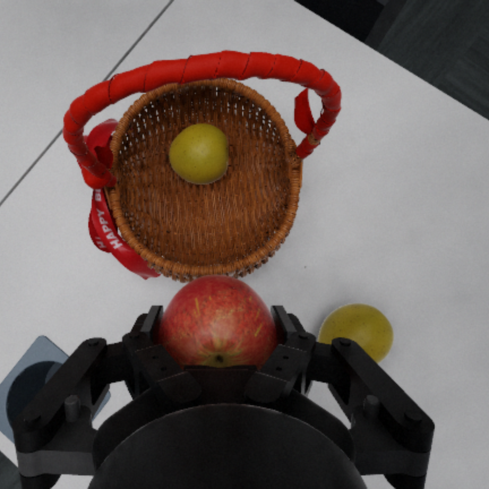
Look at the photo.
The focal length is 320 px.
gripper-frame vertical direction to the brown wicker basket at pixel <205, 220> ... up
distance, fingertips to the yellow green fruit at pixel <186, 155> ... 165 mm
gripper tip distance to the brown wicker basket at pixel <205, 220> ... 164 mm
